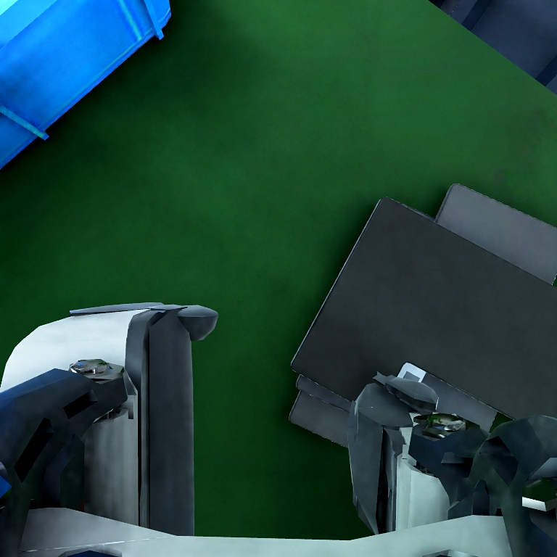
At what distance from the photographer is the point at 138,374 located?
0.070 meters

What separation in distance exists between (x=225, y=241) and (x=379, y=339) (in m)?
0.062

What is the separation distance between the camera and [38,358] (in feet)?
0.227

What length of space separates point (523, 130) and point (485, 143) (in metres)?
0.014

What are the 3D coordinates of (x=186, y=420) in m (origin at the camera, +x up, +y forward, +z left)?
(-0.028, 0.091, 0.018)

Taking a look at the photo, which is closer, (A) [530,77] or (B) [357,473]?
(B) [357,473]

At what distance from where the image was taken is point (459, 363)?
0.142 m

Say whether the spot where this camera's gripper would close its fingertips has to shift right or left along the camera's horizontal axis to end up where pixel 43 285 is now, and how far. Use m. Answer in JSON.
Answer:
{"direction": "left", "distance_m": 0.082}

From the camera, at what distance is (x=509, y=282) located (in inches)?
5.60

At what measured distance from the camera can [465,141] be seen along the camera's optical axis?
6.45 inches

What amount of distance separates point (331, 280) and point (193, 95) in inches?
3.24

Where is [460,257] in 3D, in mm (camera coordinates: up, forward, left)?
(7, 143, -56)

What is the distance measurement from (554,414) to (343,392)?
0.211ft

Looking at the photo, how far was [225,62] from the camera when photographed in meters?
0.167

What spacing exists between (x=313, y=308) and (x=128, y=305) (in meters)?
0.084

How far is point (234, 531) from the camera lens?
0.156 metres

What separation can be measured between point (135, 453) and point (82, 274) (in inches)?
4.30

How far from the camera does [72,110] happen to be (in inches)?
6.56

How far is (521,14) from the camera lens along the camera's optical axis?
547mm

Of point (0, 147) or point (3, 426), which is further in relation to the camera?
point (0, 147)

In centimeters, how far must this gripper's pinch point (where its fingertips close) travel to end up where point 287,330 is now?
4.9

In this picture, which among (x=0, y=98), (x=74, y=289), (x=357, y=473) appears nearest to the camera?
(x=357, y=473)

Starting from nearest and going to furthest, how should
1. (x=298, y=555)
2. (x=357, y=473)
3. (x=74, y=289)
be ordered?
(x=298, y=555), (x=357, y=473), (x=74, y=289)

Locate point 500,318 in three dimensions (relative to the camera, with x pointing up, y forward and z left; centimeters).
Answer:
(-1.2, 14.2, -6.8)

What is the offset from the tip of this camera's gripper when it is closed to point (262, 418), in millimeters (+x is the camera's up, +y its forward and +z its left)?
(-14, 44, 6)

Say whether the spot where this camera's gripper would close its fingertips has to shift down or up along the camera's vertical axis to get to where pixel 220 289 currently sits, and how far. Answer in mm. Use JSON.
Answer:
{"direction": "up", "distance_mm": 31}

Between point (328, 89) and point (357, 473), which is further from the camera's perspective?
point (328, 89)
